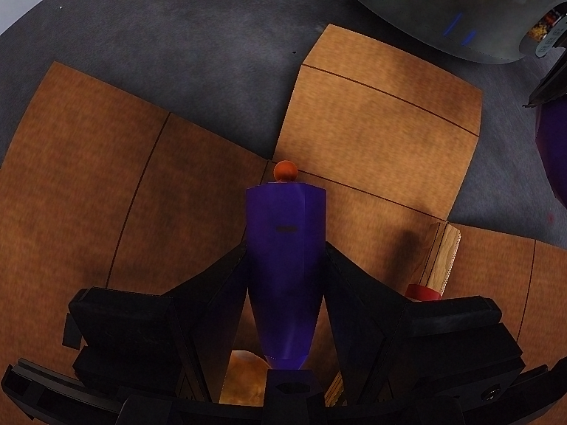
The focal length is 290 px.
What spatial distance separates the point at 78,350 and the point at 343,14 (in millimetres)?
301

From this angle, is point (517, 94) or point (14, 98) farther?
point (517, 94)

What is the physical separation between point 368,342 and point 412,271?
111 millimetres

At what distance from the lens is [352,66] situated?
5.87 inches

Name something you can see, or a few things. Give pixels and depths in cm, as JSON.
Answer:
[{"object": "purple tapered cylinder", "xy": [277, 215], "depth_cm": 11.0}]

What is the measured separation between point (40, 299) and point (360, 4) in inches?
12.41

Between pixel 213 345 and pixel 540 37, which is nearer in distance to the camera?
pixel 213 345

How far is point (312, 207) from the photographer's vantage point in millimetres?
114

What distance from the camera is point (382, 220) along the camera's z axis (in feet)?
0.561

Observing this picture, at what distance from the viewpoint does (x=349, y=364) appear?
8.6 cm

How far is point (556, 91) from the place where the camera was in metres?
0.065

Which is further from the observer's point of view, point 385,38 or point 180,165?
point 385,38

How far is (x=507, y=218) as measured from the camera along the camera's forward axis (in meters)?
0.182

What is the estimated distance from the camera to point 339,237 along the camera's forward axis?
0.167 meters

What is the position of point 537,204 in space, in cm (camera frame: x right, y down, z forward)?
(22.5, -0.8, 18.8)

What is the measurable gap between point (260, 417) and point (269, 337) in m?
0.064

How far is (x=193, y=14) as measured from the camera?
0.193 m

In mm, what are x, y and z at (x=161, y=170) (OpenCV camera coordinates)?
(-62, -22, 138)
